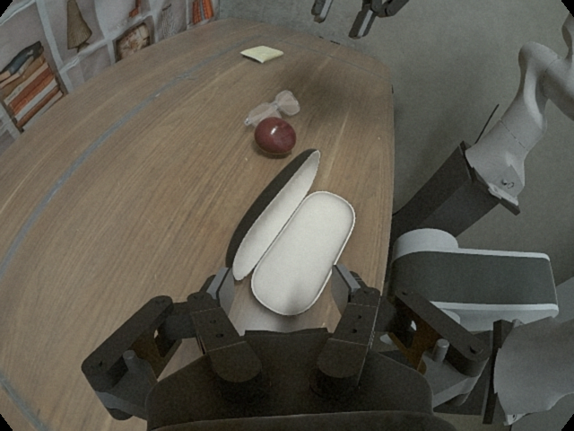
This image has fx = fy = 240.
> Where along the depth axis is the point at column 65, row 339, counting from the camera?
15.0 cm
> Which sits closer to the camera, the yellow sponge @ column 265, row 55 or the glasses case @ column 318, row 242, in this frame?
The glasses case
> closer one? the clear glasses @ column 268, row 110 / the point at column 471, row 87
The clear glasses @ column 268, row 110
